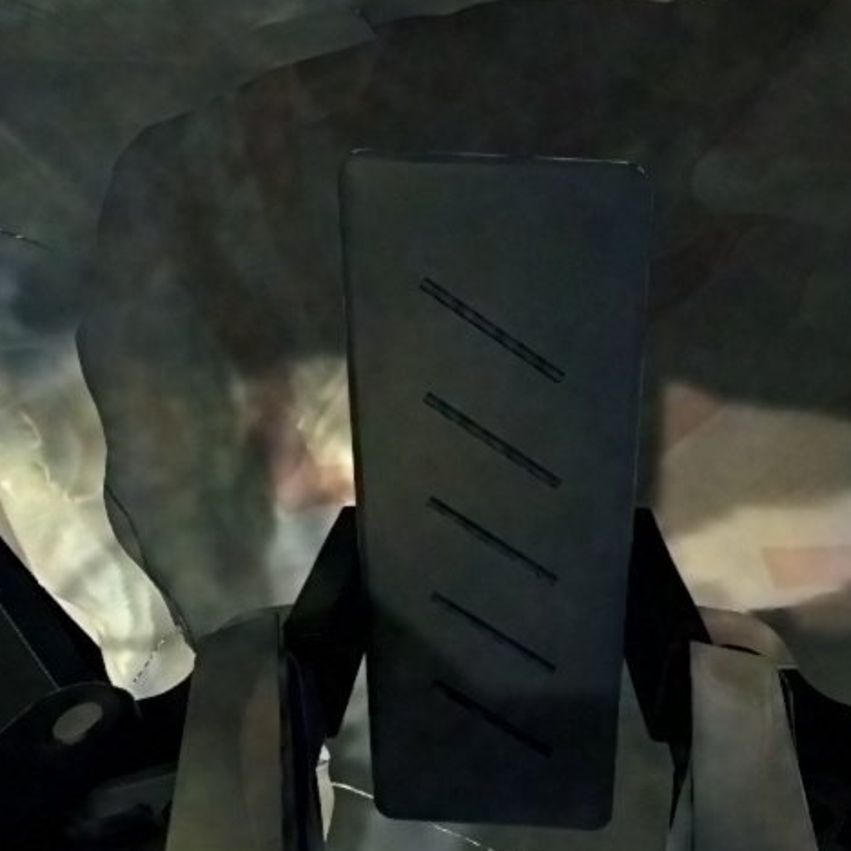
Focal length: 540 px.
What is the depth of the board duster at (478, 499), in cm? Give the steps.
Physical size ≈ 12.1 cm
Opposite edges: (462, 823), (496, 154)
Size in pixels = sqrt((496 - 462)^2 + (823 - 154)^2) = 670 px
Distance from the camera = focal length * physical size / size in pixels = 540 * 12.1 / 670 = 9.8 cm
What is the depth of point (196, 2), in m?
0.08
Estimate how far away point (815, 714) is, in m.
0.07
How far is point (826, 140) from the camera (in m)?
0.16
